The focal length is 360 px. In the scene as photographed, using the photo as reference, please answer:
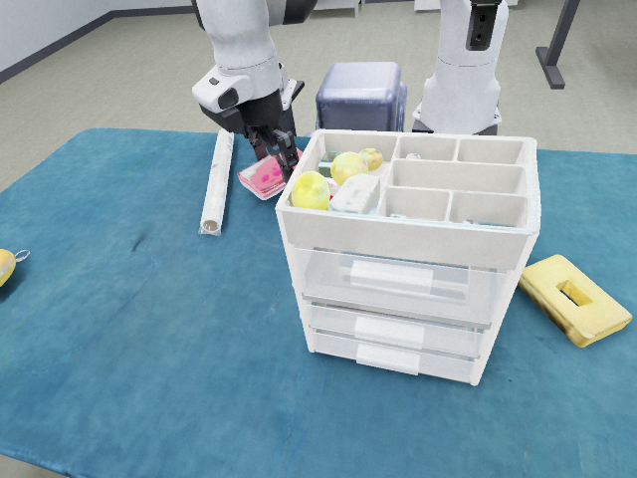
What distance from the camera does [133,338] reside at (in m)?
0.514

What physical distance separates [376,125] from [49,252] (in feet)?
2.523

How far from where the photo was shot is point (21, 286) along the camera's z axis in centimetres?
60.6

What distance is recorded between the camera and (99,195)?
75.7 cm

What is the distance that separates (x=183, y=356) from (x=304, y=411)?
18.4cm

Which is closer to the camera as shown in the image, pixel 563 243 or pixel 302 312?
pixel 302 312

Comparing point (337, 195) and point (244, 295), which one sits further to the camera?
point (244, 295)

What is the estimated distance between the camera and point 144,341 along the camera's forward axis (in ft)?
1.670

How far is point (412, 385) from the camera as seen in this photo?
42.9cm

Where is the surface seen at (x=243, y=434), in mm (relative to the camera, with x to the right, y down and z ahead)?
(-87, 225, 412)

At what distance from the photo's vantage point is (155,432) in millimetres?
424

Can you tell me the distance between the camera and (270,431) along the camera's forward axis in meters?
0.411

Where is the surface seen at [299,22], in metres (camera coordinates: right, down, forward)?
(-0.030, -0.335, 0.554)

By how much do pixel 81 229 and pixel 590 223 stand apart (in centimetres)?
89.6

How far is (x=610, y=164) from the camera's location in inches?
25.68

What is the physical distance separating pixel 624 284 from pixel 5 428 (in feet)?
2.717

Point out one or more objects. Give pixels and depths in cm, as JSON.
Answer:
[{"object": "yellow lemon-like toy", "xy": [311, 186], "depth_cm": 29.4}, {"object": "yellow rounded toy", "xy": [346, 169], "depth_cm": 32.9}, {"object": "yellow block", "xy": [606, 314], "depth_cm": 43.7}, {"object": "white long roll", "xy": [212, 214], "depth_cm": 62.4}, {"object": "white drawer box", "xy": [425, 292], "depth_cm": 29.9}]
